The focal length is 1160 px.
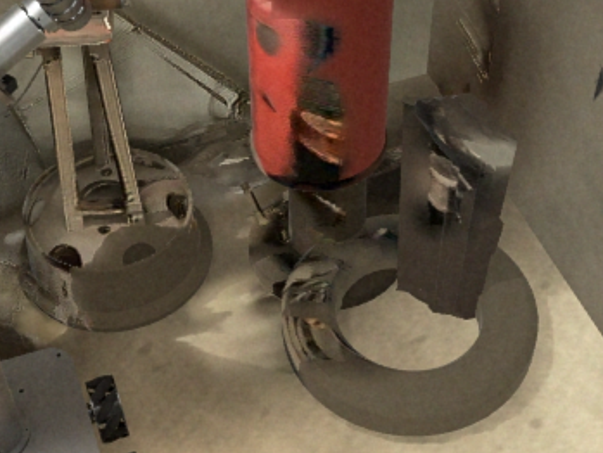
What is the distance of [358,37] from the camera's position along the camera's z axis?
2795 millimetres

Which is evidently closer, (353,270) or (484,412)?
(484,412)

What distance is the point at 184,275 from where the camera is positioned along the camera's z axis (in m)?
3.543

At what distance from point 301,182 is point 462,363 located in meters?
0.670

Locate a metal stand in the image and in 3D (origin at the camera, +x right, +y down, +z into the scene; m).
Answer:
(101, 114), at (-0.598, -0.332, 3.462)

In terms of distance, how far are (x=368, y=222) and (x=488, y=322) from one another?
0.497 metres

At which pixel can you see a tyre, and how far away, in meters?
(356, 396), 3.147 meters

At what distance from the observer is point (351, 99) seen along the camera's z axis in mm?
2933

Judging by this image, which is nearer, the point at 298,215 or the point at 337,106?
the point at 337,106

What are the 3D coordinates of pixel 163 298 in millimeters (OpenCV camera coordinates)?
(-419, 217, 3507)

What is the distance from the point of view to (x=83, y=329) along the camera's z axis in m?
3.486

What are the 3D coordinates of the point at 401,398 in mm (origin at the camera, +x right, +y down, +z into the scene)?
(271, 464, 3124)

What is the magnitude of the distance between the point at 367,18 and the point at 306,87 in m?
0.235

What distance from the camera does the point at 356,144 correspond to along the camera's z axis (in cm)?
306.3

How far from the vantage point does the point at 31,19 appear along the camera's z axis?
82.50 inches

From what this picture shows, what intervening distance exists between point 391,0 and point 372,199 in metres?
1.024

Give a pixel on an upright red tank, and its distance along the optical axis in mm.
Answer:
(344, 68), 2848 mm

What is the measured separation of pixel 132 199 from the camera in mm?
3338

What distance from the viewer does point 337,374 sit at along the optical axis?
3176 mm

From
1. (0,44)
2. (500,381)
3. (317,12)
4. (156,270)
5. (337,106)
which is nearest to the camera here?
(0,44)
